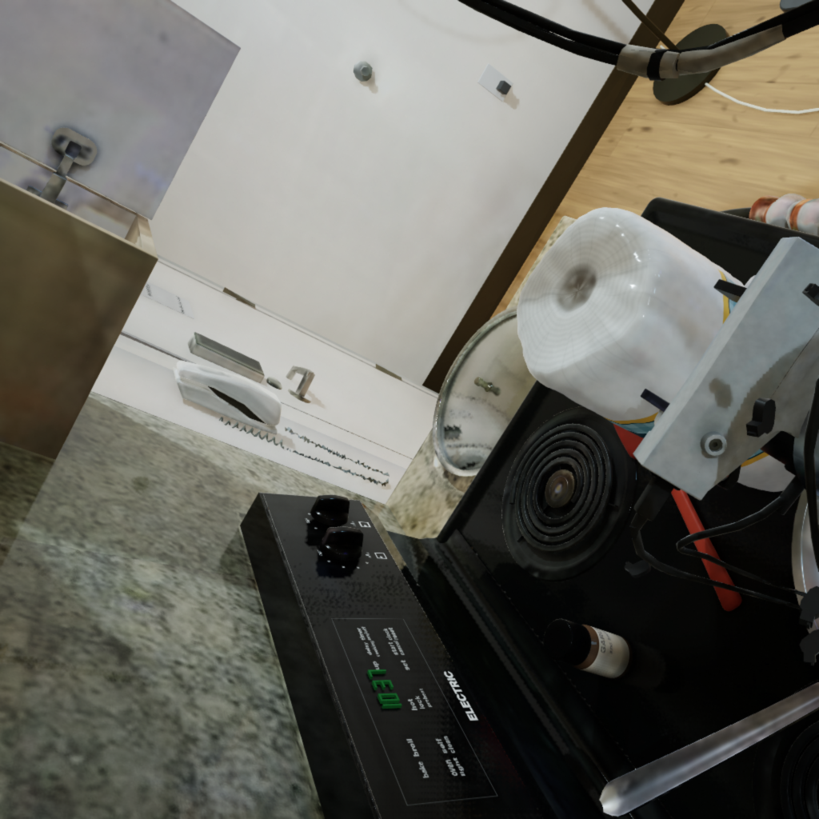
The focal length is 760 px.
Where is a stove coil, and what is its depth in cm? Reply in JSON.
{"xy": [561, 497], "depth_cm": 93.3}
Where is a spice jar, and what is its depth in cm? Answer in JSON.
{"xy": [603, 650], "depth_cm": 75.2}
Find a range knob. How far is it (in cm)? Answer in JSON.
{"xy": [331, 509], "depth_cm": 94.4}
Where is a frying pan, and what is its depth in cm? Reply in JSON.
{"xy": [618, 792], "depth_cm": 60.5}
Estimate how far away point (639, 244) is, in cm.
57.8
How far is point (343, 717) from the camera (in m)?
0.643
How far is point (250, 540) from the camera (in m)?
0.941
